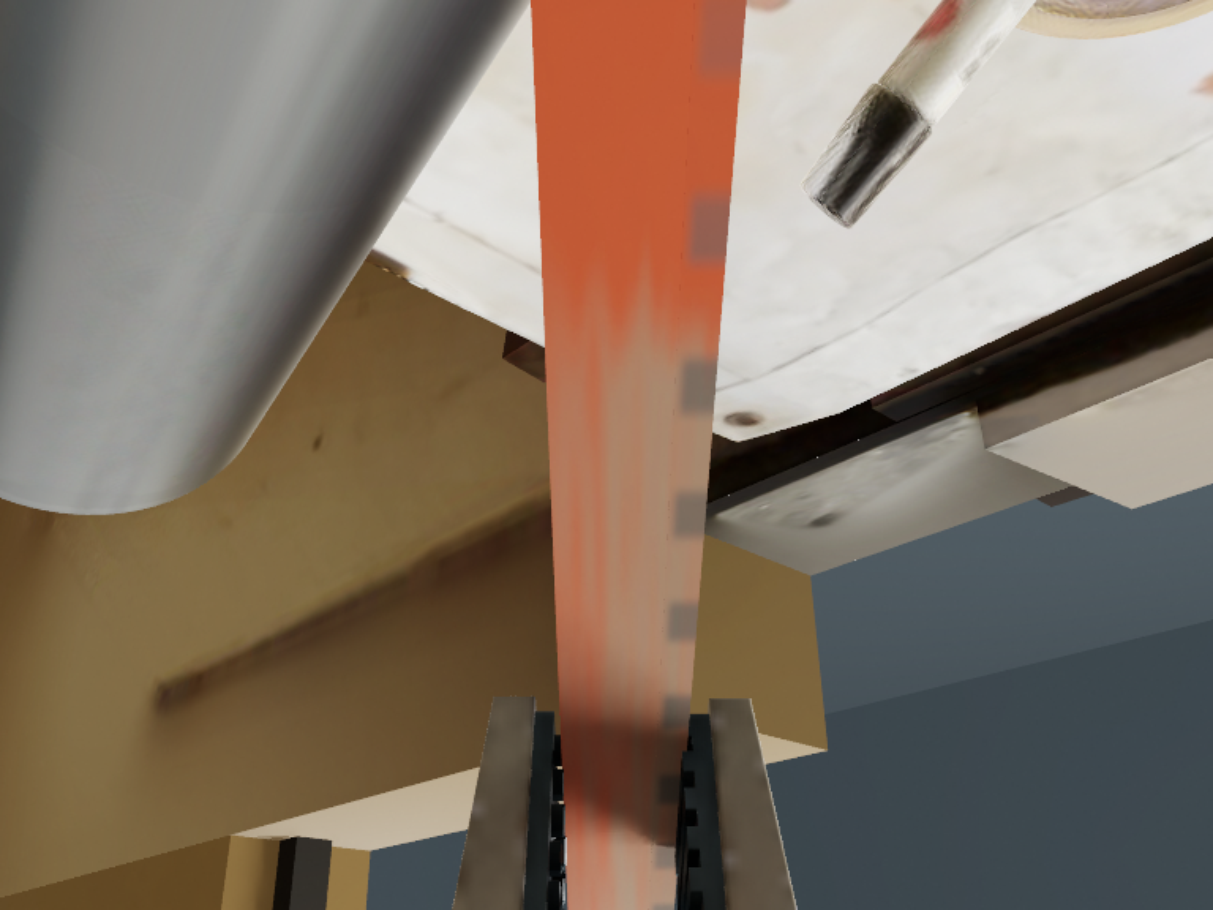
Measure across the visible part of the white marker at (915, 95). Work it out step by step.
Physical size ≈ 1.5 cm
Opposite edges: (884, 72), (942, 116)
Size in pixels = √((942 - 884)² + (116 - 72)²) = 73 px
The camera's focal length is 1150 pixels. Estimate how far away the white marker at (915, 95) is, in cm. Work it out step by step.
Depth = focal length × physical size / size in pixels = 1150 × 1.5 / 73 = 23.6 cm
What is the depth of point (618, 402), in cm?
8.5
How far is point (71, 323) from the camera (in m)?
0.234
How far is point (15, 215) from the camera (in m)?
0.211
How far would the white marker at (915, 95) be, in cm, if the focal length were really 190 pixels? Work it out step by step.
Depth = focal length × physical size / size in pixels = 190 × 1.5 / 73 = 3.9 cm
